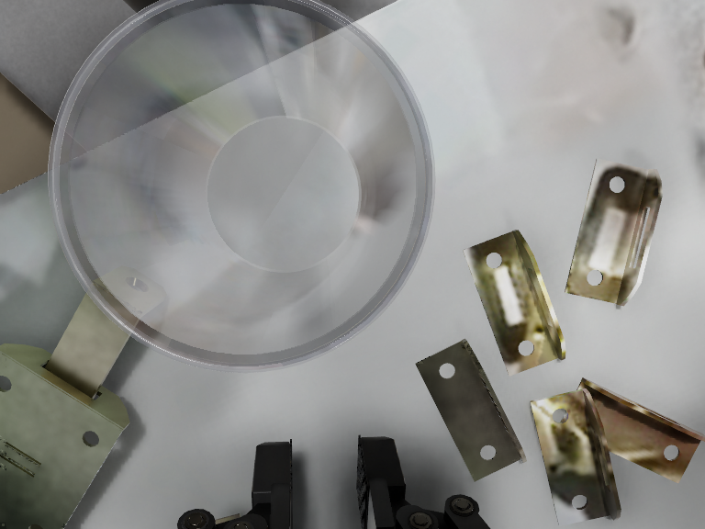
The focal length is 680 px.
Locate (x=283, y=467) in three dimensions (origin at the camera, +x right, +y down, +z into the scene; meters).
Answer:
(-0.016, 0.047, 0.156)

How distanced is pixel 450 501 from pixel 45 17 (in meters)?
0.89

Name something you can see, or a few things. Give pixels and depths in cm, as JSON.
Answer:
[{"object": "keeper plate", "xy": [639, 436], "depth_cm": 20.2}, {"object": "clear plastic cup", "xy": [192, 157], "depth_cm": 18.0}, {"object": "metal plate", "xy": [462, 402], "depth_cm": 20.1}]

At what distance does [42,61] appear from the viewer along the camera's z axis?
2.810ft

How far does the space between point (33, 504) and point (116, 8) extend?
794 mm

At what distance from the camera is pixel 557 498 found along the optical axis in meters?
0.20

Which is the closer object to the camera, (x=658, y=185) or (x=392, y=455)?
(x=392, y=455)

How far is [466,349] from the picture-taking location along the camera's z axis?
0.20 m

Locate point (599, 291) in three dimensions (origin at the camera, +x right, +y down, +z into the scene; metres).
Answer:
(0.072, 0.008, 0.199)

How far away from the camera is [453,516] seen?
0.467 feet

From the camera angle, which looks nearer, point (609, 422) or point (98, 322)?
point (98, 322)

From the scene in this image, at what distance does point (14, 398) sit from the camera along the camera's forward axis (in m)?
0.18

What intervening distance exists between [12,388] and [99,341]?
2.7 cm

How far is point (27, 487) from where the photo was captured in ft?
0.62

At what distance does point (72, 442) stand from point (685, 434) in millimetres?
175

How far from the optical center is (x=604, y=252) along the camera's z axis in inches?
7.78

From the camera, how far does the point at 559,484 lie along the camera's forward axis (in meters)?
0.20

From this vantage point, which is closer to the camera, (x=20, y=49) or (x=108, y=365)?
(x=108, y=365)
